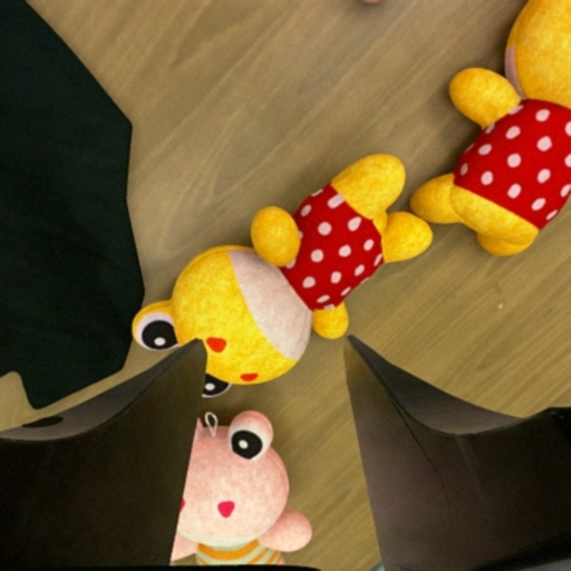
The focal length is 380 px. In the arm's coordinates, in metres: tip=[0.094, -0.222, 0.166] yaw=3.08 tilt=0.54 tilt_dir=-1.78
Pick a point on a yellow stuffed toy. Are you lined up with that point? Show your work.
Yellow stuffed toy: at (251, 303)
Going straight down, the gripper lands at: (263, 257)
Offset right in the picture ≈ -0.010 m
Offset up in the picture ≈ -0.022 m
Picture right, in the arm's axes = (cos(yaw), sin(yaw)) = (cos(3.08), sin(3.08)) = (-0.998, 0.062)
Picture up, in the arm's axes = (-sin(yaw), cos(yaw)) = (-0.062, -0.998)
Move = offset right × picture right + offset up × picture up = -0.010 × (-0.998, 0.062) + (-0.022) × (-0.062, -0.998) = (0.011, 0.021) m
New position = tip + move = (0.094, -0.222) + (0.011, 0.021) = (0.105, -0.201) m
Length of the move = √(0.011² + 0.021²) = 0.024 m
Lined up (within 0.02 m)? 0.024 ≥ 0.02, so no
